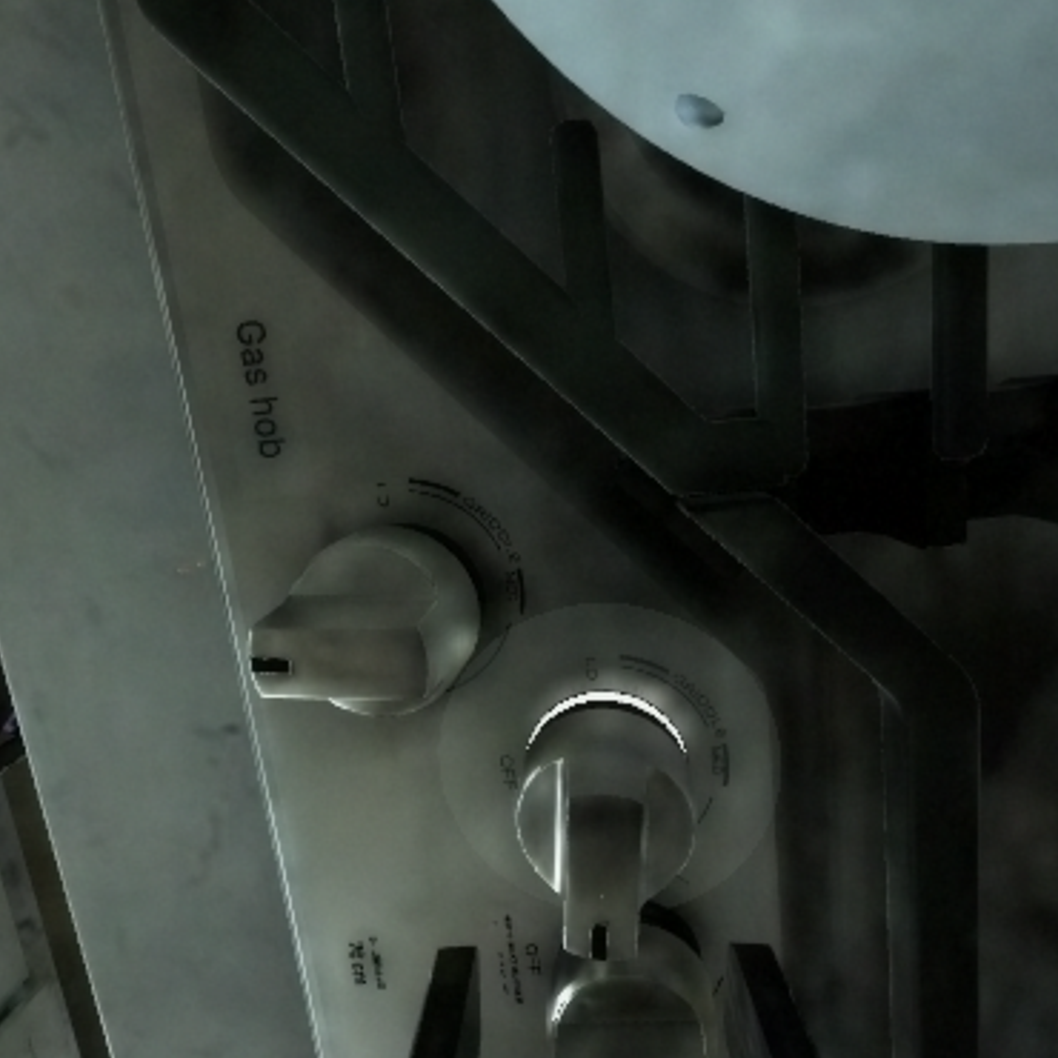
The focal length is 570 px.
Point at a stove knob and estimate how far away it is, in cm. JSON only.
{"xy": [581, 776], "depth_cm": 12.0}
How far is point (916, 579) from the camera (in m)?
0.181
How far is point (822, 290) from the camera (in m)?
0.167
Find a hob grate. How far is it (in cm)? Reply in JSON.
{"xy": [950, 753], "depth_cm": 12.0}
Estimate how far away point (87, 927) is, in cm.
17.8
